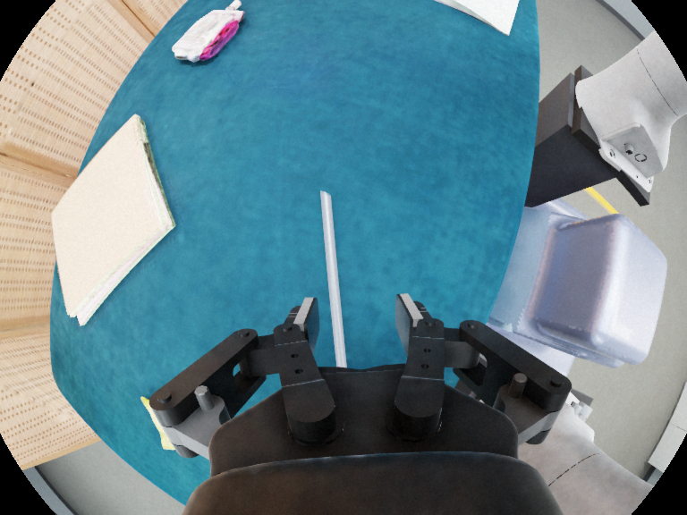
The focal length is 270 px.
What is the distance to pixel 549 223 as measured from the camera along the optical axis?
40.3 centimetres

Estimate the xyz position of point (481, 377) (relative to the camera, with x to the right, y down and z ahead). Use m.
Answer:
(0.059, 0.051, 0.095)

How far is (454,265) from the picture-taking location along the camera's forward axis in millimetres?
264

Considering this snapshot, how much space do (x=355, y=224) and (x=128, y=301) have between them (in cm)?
33.4

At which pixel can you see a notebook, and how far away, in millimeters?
(90, 306), 284 millimeters

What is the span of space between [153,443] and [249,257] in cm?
37.3

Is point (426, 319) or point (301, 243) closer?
point (426, 319)

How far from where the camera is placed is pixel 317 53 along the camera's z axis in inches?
11.12

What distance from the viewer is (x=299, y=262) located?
0.274 m

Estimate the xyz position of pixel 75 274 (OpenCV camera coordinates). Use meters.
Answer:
(-0.442, 0.029, 0.279)

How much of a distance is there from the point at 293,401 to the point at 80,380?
0.596 m

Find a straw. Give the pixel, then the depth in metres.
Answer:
(328, 249), 0.262 metres

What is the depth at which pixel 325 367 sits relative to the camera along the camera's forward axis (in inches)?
3.42

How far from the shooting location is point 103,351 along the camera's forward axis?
29.2 centimetres

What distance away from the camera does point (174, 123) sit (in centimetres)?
29.3

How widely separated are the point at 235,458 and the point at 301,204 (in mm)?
253

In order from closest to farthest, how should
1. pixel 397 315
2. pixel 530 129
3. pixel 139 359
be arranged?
pixel 397 315 < pixel 530 129 < pixel 139 359

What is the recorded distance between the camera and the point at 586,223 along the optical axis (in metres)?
0.304
